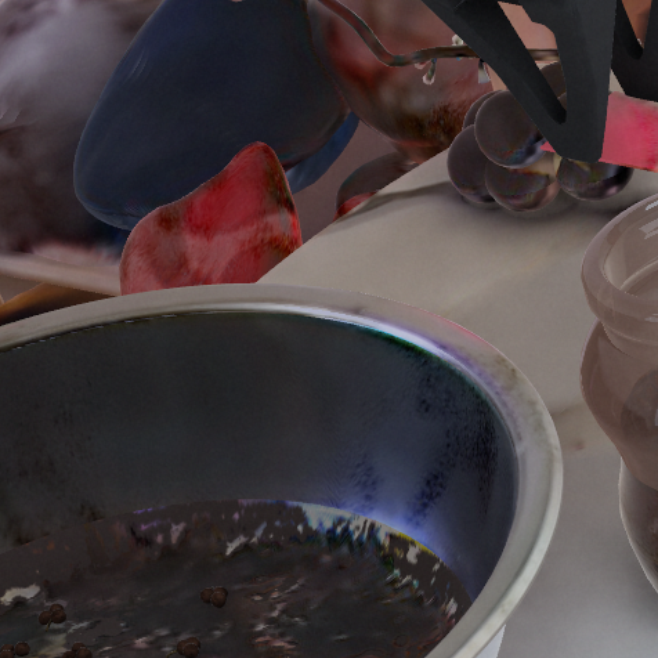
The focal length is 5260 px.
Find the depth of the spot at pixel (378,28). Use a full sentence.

The depth at the spot at pixel (378,28) is 1.98 meters.

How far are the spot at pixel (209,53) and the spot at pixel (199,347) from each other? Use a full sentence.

Between the spot at pixel (209,53) and the spot at pixel (199,347), the distance is 0.46 meters.

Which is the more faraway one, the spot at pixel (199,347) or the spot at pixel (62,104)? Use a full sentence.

Of the spot at pixel (199,347) and the spot at pixel (62,104), the one with the larger depth is the spot at pixel (62,104).

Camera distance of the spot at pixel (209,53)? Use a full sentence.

The distance between the lens and the spot at pixel (209,53) is 2.00 meters.

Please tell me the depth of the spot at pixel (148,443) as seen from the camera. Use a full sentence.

From where the picture was taken, the spot at pixel (148,443) is about 1.57 meters away.

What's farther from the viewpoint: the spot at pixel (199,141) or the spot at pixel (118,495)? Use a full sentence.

Depth comparison of the spot at pixel (199,141) and the spot at pixel (118,495): the farther is the spot at pixel (199,141).

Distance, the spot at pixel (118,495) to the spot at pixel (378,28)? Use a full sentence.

A straight line from the spot at pixel (118,495) to the spot at pixel (378,28) would be 0.45 meters long.

